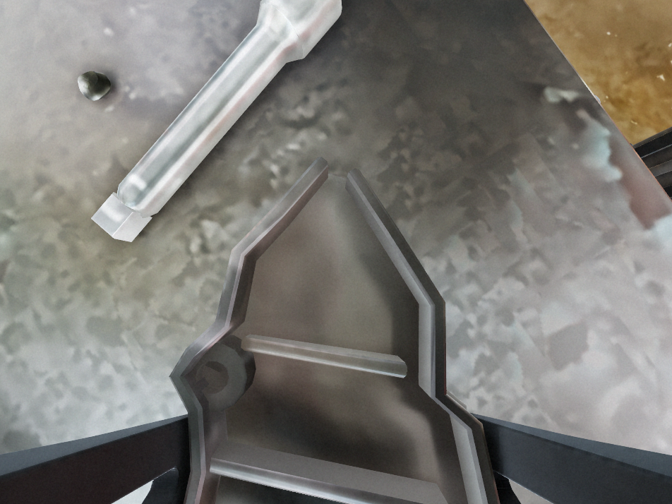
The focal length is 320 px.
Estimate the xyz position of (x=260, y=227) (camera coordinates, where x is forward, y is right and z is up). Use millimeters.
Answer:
(79, -19, 5)

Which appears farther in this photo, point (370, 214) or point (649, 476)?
point (370, 214)

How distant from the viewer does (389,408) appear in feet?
0.251

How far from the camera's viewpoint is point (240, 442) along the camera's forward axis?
8.3 cm

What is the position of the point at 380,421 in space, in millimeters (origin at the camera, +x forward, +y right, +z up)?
(76, 10, -42)

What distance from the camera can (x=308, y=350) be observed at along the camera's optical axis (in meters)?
0.077

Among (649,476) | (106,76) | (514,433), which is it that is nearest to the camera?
(649,476)

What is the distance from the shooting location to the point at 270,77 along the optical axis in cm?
13.7

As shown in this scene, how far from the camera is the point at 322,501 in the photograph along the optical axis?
7.5cm

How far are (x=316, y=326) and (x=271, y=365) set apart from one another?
0.016m

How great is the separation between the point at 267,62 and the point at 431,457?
0.144 m

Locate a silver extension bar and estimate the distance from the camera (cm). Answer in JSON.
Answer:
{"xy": [296, 32], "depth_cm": 13.1}

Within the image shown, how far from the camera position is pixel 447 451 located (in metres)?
0.072

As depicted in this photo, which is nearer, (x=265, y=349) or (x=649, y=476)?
(x=649, y=476)

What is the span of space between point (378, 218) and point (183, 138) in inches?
3.53

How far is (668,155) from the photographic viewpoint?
475mm

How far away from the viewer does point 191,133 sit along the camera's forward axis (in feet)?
0.415
